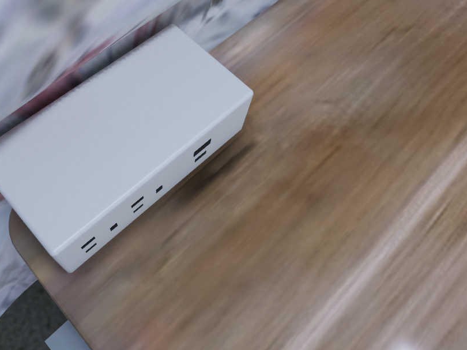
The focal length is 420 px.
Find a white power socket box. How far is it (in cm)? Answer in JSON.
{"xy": [106, 119], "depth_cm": 21.8}
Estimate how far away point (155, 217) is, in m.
0.241
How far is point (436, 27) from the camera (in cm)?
32.3
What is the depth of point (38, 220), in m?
0.191
